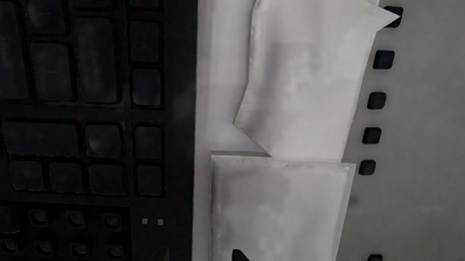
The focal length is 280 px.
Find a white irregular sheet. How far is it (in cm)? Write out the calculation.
Pixel: (308, 24)
Opposite edges: (247, 42), (361, 81)
Size in the image = √((361 - 247)² + (81 - 42)²) = 120 px
Physical size ≈ 5.3 cm
Distance = focal length · physical size / size in the image = 280 · 5.3 / 120 = 12.4 cm
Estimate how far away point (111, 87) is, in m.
0.12
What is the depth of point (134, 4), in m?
0.11
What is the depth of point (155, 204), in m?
0.14
